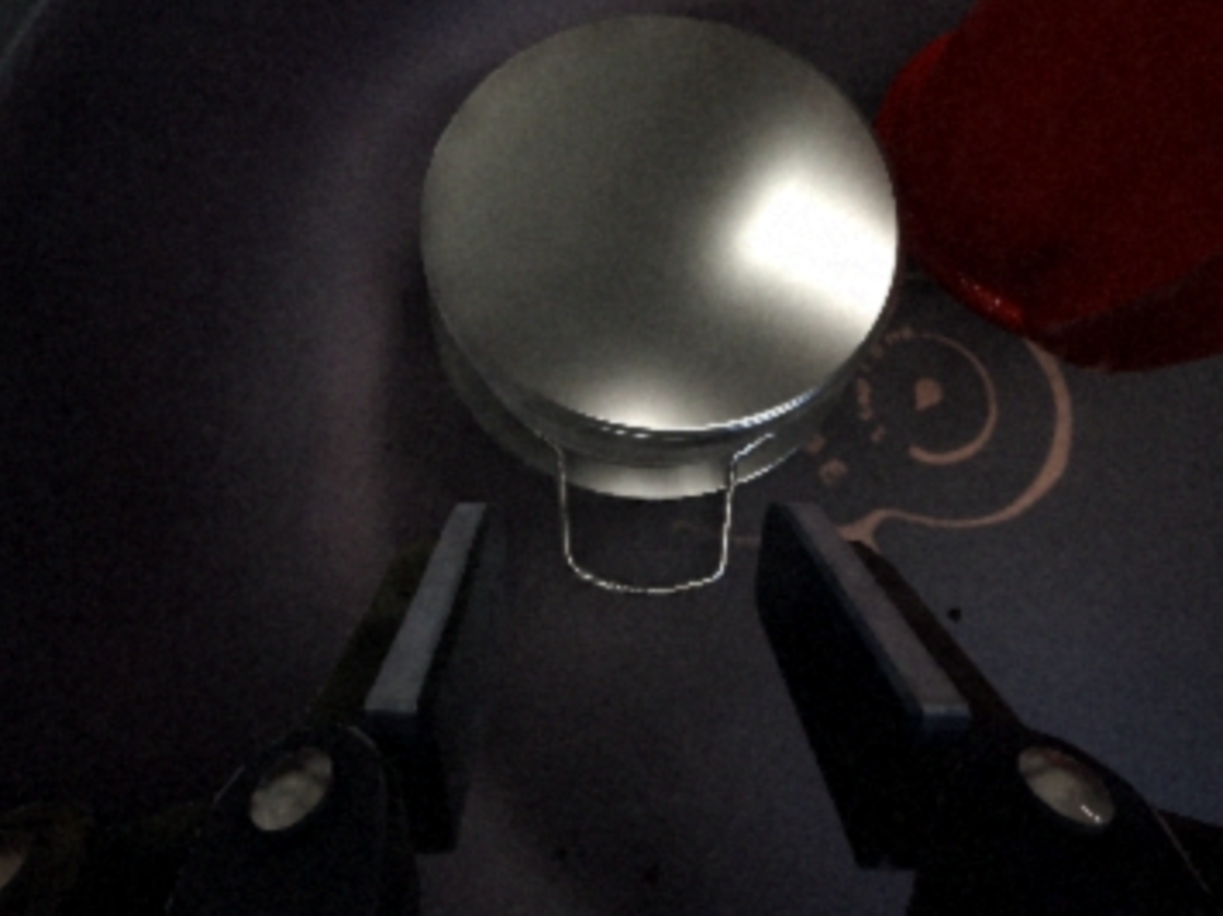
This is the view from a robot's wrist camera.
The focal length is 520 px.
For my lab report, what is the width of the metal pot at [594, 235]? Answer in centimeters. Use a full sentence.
A grasp on the metal pot at [594, 235] requires a jaw opening of about 9.2 centimeters.
